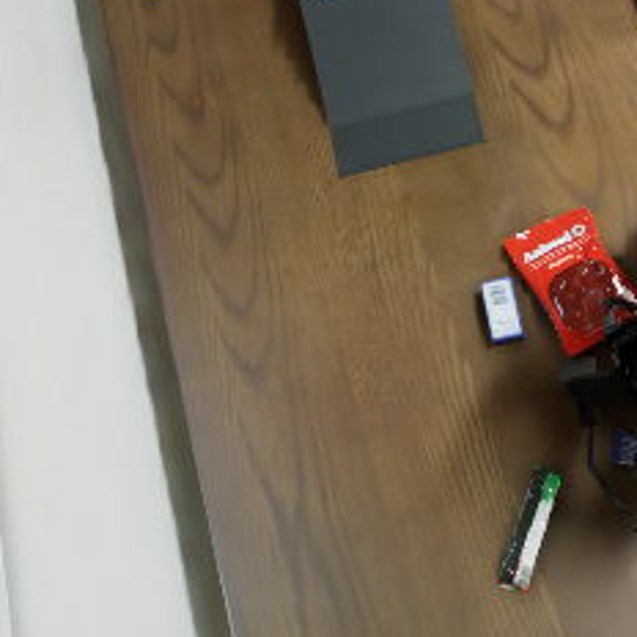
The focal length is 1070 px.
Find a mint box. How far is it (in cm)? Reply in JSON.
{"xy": [495, 317], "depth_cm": 128.4}
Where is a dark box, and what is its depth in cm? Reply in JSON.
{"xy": [388, 91], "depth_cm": 146.3}
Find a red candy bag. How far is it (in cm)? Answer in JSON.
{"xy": [564, 248], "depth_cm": 130.6}
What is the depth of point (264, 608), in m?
1.211
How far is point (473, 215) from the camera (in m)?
1.373
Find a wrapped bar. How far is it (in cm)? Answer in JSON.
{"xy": [525, 558], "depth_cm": 116.1}
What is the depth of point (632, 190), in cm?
134.4
